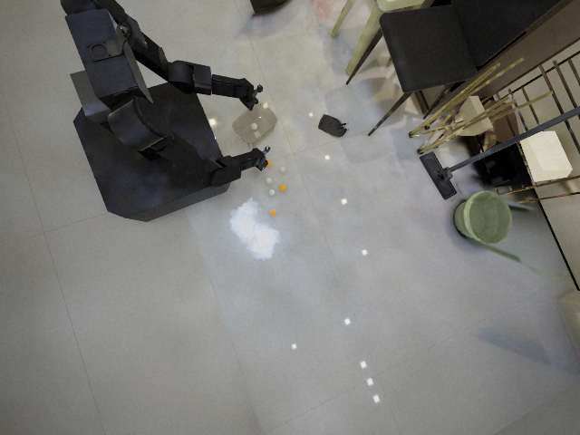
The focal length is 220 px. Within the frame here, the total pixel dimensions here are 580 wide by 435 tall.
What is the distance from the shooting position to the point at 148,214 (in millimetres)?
1161

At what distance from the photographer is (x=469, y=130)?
4.153 feet

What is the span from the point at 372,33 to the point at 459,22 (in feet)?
1.42

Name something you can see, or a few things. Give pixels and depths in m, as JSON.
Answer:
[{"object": "green plastic basin", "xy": [490, 226], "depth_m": 1.548}, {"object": "black chair", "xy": [444, 42], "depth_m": 1.133}, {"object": "grey flat mop", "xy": [430, 159], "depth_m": 1.593}, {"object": "clear grey plastic tub", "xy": [241, 129], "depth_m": 1.436}, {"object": "cream angular block", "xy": [551, 163], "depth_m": 1.318}]

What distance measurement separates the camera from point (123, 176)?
1.10 meters

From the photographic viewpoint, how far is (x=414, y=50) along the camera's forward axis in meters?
1.10

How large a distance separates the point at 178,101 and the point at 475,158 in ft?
5.70

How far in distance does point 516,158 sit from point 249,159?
1697 millimetres

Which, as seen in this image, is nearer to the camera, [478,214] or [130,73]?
[130,73]

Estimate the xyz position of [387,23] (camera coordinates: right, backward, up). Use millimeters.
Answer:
(484, -1107, 965)

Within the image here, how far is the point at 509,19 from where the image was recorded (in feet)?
3.11

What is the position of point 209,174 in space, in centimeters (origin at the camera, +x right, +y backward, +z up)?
(-34.5, -95.9, 18.5)

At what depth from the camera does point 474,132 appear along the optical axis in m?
1.25

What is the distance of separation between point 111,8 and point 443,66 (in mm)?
1391

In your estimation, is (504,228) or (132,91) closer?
(132,91)

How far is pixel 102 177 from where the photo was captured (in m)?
1.08

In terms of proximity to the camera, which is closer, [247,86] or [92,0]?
[92,0]

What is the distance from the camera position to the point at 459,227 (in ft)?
5.02
